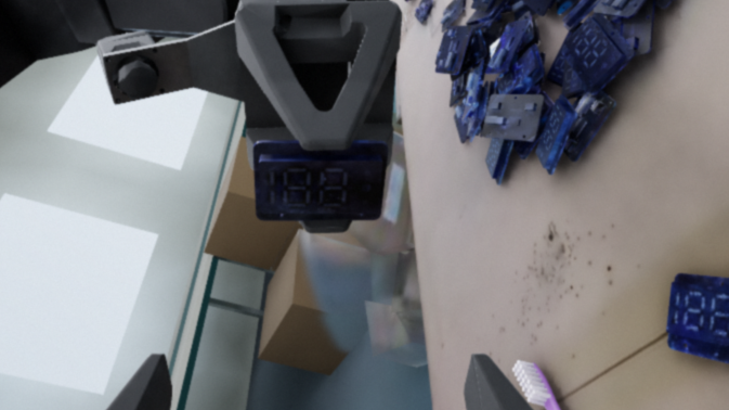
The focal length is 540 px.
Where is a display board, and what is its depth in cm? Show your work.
Location: (596, 63)
Edge pixels: (575, 71), (618, 31)
Size in the image = √((618 − 575)² + (71 − 31)²) = 59 px
Real size ≈ 3.3 cm
Depth = focal length × real size ÷ size in the image = 540 × 3.3 ÷ 59 = 30.2 cm
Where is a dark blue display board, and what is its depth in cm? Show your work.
Location: (290, 179)
Edge pixels: (254, 180), (384, 180)
Size in the image = 384 − 254 = 130 px
Real size ≈ 4.3 cm
Depth = focal length × real size ÷ size in the image = 540 × 4.3 ÷ 130 = 17.9 cm
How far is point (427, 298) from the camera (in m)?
0.469
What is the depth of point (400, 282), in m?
1.873
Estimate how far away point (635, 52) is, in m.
0.298
